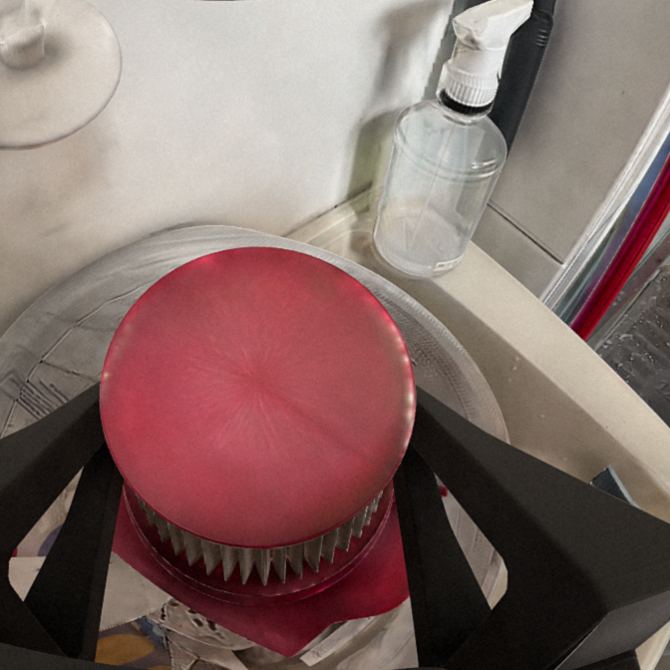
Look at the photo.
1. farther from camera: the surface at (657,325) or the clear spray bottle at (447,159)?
The surface at (657,325).
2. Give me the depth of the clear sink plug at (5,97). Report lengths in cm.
Approximately 5.9 centimetres.
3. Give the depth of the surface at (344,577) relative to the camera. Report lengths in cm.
About 14.5 centimetres.
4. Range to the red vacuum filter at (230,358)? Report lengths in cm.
I'd estimate 7.4 centimetres.
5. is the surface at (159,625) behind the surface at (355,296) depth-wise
Yep.
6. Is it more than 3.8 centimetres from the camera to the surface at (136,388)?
Yep.
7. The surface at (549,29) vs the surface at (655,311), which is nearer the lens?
Closer: the surface at (549,29)
